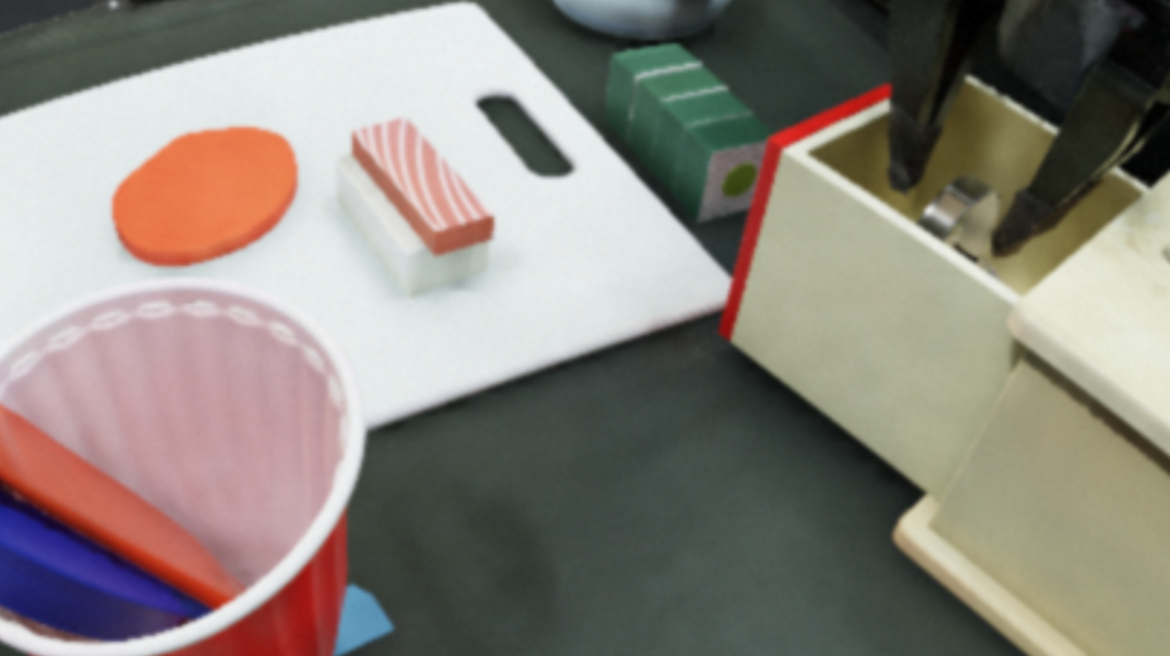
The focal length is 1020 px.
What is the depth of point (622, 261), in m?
0.401
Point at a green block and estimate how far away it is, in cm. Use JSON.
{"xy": [628, 70], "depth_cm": 44.1}
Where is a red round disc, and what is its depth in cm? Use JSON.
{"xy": [235, 195], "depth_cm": 37.3}
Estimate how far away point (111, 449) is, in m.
0.228
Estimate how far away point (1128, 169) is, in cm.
49.6
